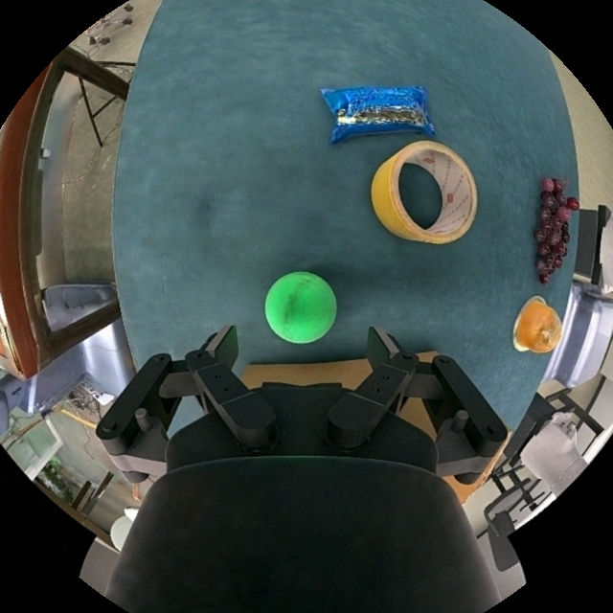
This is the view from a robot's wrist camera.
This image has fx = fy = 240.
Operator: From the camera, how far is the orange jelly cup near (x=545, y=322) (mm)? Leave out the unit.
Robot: 218
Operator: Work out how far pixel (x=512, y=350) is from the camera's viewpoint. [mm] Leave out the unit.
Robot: 280
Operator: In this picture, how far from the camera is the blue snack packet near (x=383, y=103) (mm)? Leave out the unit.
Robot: 156
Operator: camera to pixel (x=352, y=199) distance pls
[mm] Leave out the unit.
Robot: 219
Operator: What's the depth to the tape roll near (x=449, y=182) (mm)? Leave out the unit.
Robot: 191
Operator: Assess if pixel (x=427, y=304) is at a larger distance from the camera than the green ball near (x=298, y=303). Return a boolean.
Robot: True
